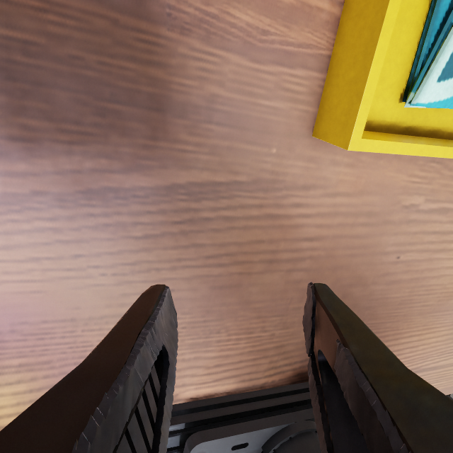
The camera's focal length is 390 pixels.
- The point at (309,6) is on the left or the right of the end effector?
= right
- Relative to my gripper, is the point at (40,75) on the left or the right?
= left
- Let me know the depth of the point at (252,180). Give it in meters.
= 0.273
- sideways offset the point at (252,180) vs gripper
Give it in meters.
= right 0.012
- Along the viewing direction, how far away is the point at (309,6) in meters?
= 0.237
